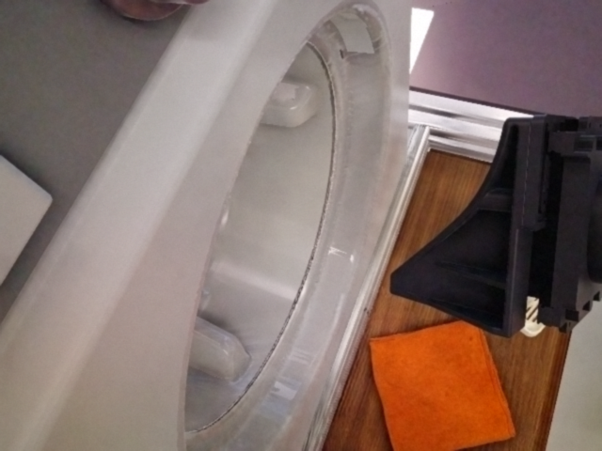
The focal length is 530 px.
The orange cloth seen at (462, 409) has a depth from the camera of 45cm.
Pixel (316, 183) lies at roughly 42cm from the camera.
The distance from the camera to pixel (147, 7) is 12cm.
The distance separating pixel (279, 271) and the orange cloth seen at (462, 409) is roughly 19cm.
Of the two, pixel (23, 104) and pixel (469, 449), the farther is pixel (469, 449).
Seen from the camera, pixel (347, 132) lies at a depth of 39cm.
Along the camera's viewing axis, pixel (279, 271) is 43cm out.
